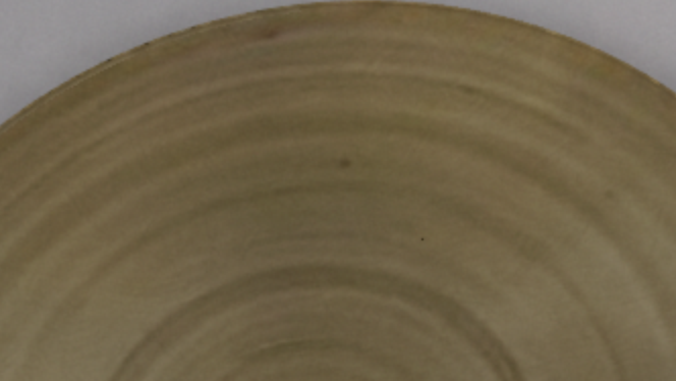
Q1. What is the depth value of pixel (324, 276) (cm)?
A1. 63.9cm

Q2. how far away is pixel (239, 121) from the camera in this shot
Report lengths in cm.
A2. 66.1cm

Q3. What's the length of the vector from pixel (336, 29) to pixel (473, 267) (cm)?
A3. 9.2cm

